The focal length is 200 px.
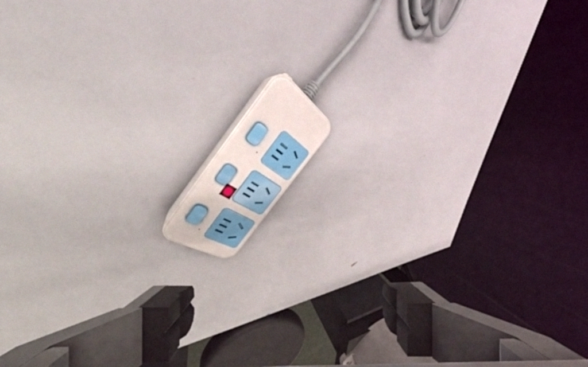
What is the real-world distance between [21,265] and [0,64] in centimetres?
15.1

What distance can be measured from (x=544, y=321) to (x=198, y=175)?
59.67 inches

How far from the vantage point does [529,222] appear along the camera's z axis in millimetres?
849

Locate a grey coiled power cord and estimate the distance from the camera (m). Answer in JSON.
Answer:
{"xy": [434, 15], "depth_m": 0.194}

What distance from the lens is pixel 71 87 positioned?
135 millimetres

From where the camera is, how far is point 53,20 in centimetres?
12.1

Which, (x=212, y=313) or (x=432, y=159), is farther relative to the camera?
(x=432, y=159)

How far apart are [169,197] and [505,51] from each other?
45.8cm

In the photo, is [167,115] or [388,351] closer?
[167,115]

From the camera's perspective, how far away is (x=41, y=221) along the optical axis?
15.6 cm

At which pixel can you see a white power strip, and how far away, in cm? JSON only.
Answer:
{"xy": [223, 185], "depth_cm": 16.9}

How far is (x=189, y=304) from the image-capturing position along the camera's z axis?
0.08 m

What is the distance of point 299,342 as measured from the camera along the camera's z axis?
67.7 cm

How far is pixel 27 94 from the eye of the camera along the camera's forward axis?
0.423ft

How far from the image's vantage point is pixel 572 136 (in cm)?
71.5

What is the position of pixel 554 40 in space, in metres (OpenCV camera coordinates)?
(0.928, -0.511, 0.711)

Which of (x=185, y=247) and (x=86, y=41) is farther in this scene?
(x=185, y=247)

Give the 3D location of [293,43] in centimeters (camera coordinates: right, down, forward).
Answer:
(0.0, -12.3, 17.4)

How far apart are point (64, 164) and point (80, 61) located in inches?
2.94
